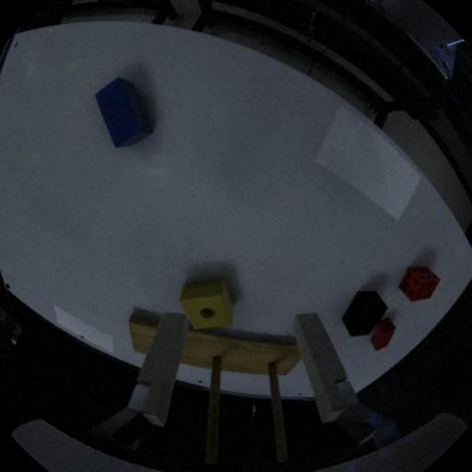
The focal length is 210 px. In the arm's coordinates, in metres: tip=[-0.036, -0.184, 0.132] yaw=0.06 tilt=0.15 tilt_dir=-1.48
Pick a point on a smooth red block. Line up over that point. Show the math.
Smooth red block: at (379, 336)
Where the gripper would land: (239, 257)
Error right in the picture ~ 0.252 m
Error up in the picture ~ -0.163 m
Picture right, in the arm's axes = (cos(yaw), sin(yaw)) = (cos(0.06), sin(0.06)) = (0.998, 0.060)
Picture up, in the arm's axes = (-sin(yaw), cos(yaw)) = (-0.060, 0.998)
Move = error right * picture right + error up * picture up = 0.252 * (0.998, 0.060) + (-0.163) * (-0.060, 0.998) = (0.261, -0.148) m
New position = tip + move = (-0.036, -0.184) + (0.261, -0.148) = (0.225, -0.332) m
Distance to move = sqrt(0.261**2 + (-0.148)**2) = 0.300 m
Lined up to begin with (within 0.02 m)? 0.300 >= 0.02, so no
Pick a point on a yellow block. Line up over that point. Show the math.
Yellow block: at (209, 300)
Where the gripper would land: (239, 257)
Error right in the picture ~ -0.032 m
Error up in the picture ~ -0.035 m
Picture right, in the arm's axes = (cos(yaw), sin(yaw)) = (cos(0.06), sin(0.06)) = (0.998, 0.060)
Picture up, in the arm's axes = (-sin(yaw), cos(yaw)) = (-0.060, 0.998)
Move = error right * picture right + error up * picture up = -0.032 * (0.998, 0.060) + (-0.035) * (-0.060, 0.998) = (-0.030, -0.037) m
New position = tip + move = (-0.036, -0.184) + (-0.030, -0.037) = (-0.066, -0.221) m
Distance to move = sqrt((-0.030)**2 + (-0.037)**2) = 0.048 m
Lined up to begin with (within 0.02 m)? 0.048 >= 0.02, so no
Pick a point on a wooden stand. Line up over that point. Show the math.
Wooden stand: at (200, 350)
Where the gripper would land: (239, 257)
Error right in the picture ~ -0.057 m
Error up in the picture ~ -0.155 m
Picture right, in the arm's axes = (cos(yaw), sin(yaw)) = (cos(0.06), sin(0.06)) = (0.998, 0.060)
Picture up, in the arm's axes = (-sin(yaw), cos(yaw)) = (-0.060, 0.998)
Move = error right * picture right + error up * picture up = -0.057 * (0.998, 0.060) + (-0.155) * (-0.060, 0.998) = (-0.048, -0.158) m
New position = tip + move = (-0.036, -0.184) + (-0.048, -0.158) = (-0.084, -0.342) m
Distance to move = sqrt((-0.048)**2 + (-0.158)**2) = 0.165 m
Lined up to begin with (within 0.02 m)? 0.165 >= 0.02, so no
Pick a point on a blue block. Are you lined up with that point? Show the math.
Blue block: at (124, 111)
Where the gripper would land: (239, 257)
Error right in the picture ~ -0.096 m
Error up in the picture ~ 0.155 m
Picture right, in the arm's axes = (cos(yaw), sin(yaw)) = (cos(0.06), sin(0.06)) = (0.998, 0.060)
Picture up, in the arm's axes = (-sin(yaw), cos(yaw)) = (-0.060, 0.998)
Move = error right * picture right + error up * picture up = -0.096 * (0.998, 0.060) + 0.155 * (-0.060, 0.998) = (-0.105, 0.149) m
New position = tip + move = (-0.036, -0.184) + (-0.105, 0.149) = (-0.141, -0.035) m
Distance to move = sqrt((-0.105)**2 + 0.149**2) = 0.182 m
Lined up (within 0.02 m)? 0.182 >= 0.02, so no
